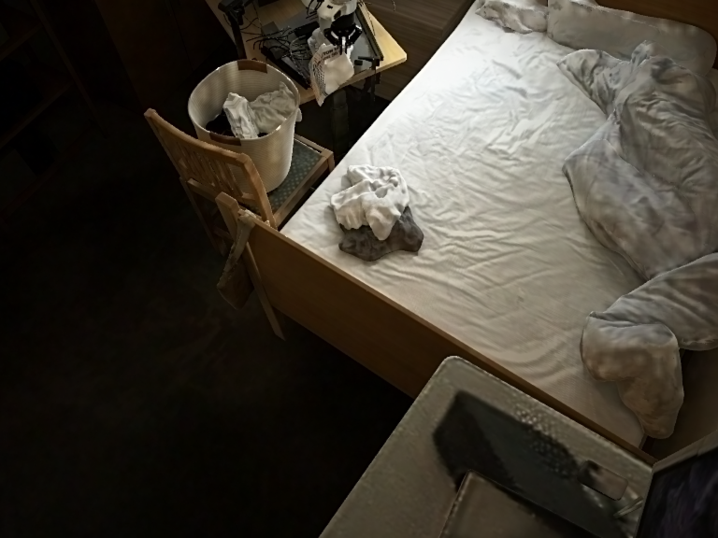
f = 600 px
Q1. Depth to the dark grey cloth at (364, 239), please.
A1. ~2.27 m

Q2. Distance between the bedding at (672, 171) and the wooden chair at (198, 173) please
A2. ~1.75 m

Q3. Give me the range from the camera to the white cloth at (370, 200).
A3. ~2.28 m

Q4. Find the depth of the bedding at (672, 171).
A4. ~2.22 m

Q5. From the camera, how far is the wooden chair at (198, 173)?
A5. ~2.30 m

